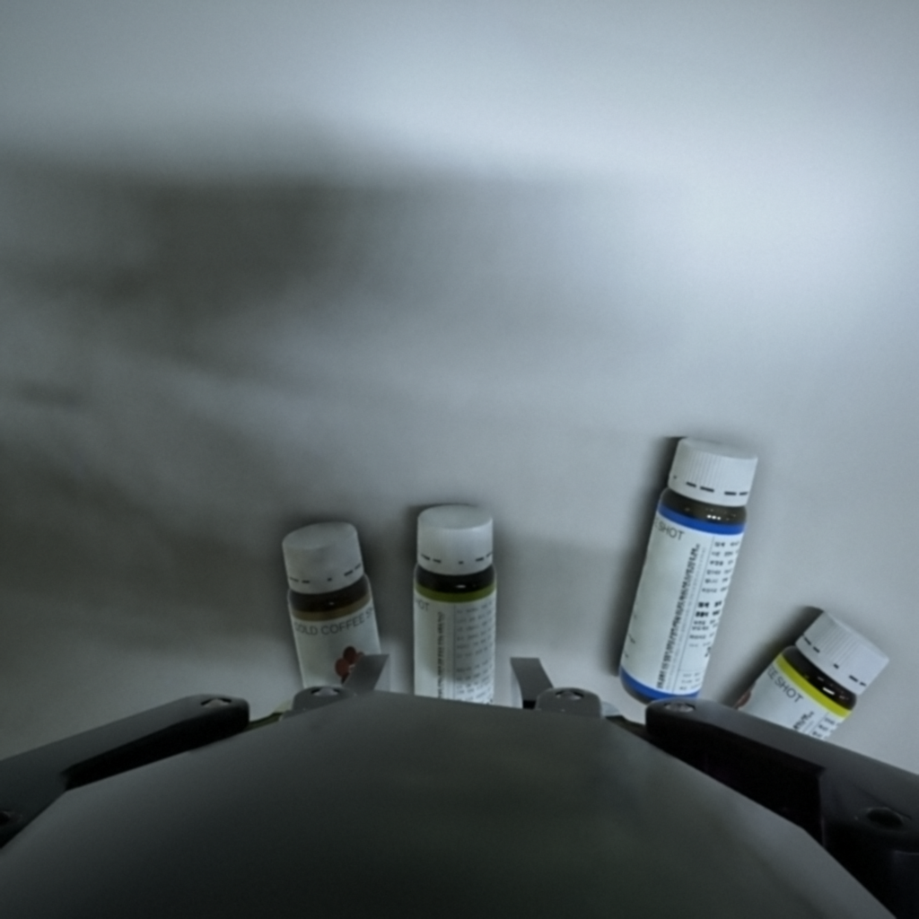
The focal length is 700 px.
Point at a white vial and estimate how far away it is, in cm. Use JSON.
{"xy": [678, 542], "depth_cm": 19.4}
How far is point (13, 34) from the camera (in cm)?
18.1
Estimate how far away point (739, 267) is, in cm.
19.6
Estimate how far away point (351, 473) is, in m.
0.211
